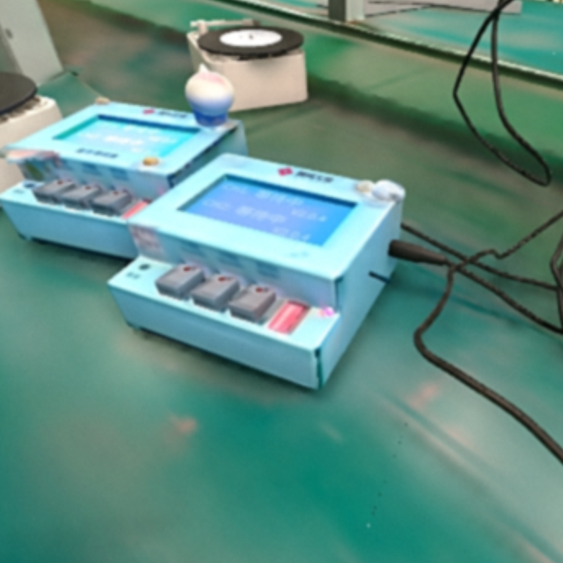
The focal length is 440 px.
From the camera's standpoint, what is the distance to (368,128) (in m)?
0.451

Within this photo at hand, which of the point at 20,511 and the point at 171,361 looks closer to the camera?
the point at 20,511

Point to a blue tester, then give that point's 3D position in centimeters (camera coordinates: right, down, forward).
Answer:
(307, 284), at (1.2, 0.4, 17.5)

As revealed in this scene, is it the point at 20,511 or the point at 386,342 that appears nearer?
the point at 20,511

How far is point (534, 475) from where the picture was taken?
13.7cm

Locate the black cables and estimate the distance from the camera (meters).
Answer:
(416, 251), 0.208 meters

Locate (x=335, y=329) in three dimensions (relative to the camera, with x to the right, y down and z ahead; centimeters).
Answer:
(2.3, 2.1, 17.4)

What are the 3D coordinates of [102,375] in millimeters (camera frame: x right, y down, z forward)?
(-77, 45, 204)

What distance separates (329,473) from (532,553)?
0.074 metres

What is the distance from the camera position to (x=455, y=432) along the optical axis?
157 mm

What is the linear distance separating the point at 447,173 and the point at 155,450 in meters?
0.312

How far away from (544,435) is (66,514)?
157mm

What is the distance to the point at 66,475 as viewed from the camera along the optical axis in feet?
0.541

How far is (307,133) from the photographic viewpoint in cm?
45.0

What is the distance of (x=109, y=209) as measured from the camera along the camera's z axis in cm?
24.9

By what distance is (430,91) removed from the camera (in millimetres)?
526

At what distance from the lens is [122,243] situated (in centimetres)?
25.6

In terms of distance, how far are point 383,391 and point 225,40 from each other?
0.434 meters
